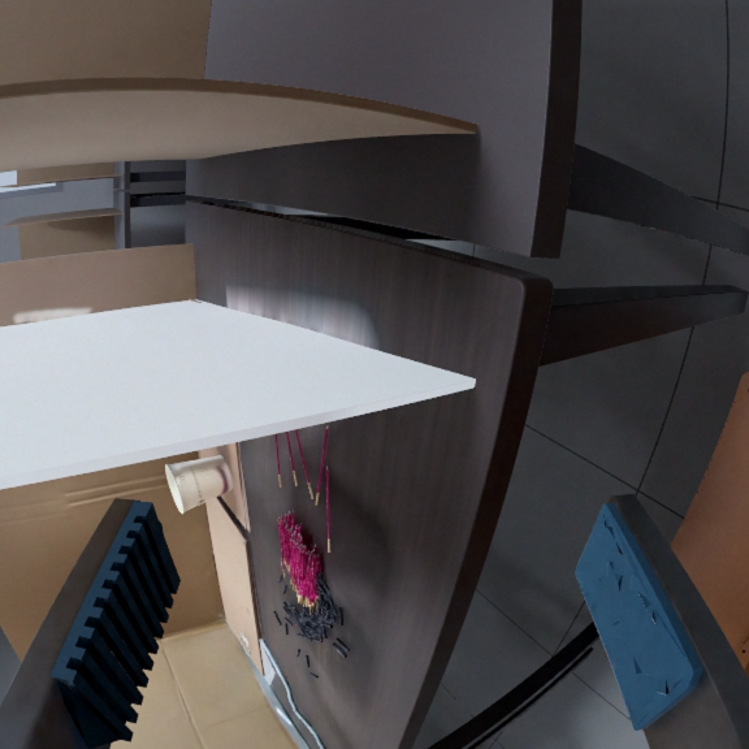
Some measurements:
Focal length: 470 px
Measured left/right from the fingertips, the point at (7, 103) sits 0.119 metres to the left.
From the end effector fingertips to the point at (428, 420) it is 0.188 metres.
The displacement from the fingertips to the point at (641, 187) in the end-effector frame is 0.205 metres to the right, 0.066 metres up and 0.254 metres forward.
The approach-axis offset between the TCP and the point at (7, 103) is 0.072 metres.
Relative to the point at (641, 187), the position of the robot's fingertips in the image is lower.
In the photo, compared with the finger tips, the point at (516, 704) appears lower.
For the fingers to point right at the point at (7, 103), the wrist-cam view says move up.
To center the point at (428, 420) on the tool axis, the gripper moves 0.037 metres to the right and 0.075 metres down.
